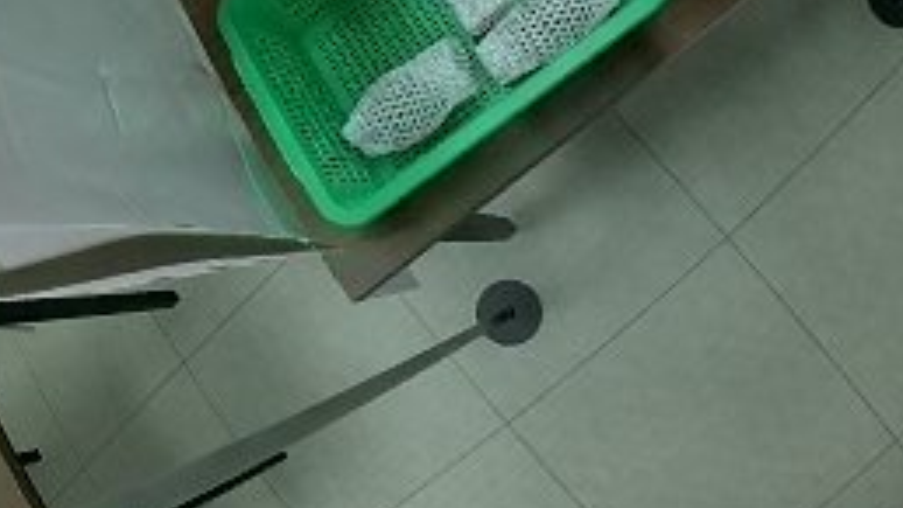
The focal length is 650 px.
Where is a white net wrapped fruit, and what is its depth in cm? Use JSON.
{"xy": [383, 103], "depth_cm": 56.4}
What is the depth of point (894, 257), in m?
1.188
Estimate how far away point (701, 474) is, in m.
1.216
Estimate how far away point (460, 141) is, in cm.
50.6
